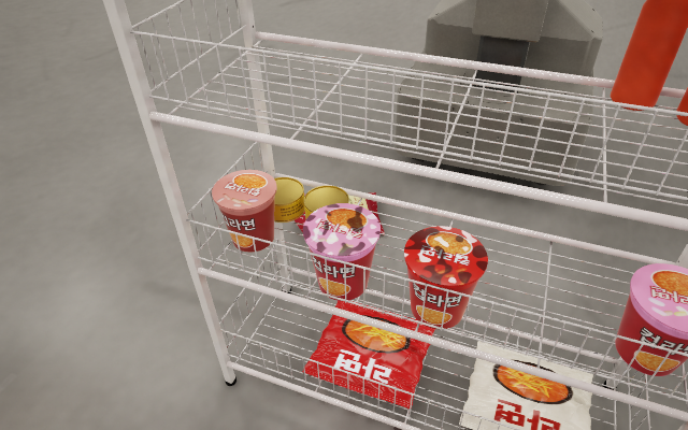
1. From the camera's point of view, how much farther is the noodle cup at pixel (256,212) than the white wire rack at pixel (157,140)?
Roughly 12.4 cm.
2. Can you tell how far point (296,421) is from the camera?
Roughly 92.1 cm.
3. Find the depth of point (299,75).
Roughly 201.3 cm.
